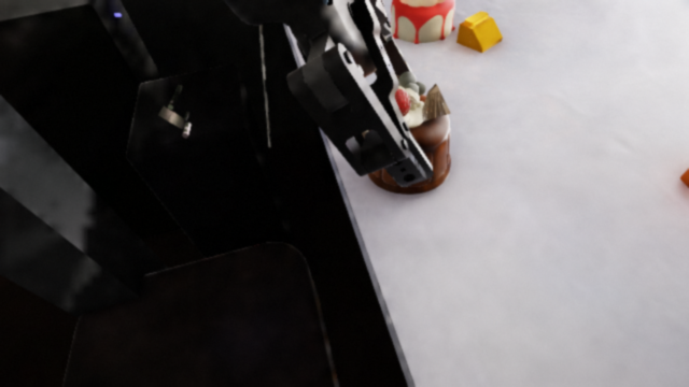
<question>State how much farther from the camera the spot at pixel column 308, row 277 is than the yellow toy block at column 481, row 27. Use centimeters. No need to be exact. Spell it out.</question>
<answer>Forty-four centimetres</answer>
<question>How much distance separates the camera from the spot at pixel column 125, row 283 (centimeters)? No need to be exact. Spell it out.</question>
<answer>Seventy-four centimetres</answer>
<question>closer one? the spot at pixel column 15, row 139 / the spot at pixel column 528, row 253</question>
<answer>The spot at pixel column 528, row 253</answer>
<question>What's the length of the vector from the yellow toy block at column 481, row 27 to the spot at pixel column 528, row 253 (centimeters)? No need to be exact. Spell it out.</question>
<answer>Twenty-four centimetres</answer>
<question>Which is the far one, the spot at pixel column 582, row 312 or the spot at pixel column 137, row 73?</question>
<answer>The spot at pixel column 137, row 73</answer>
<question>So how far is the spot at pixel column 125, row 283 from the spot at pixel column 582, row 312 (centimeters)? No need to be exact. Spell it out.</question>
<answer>Eighty-one centimetres</answer>
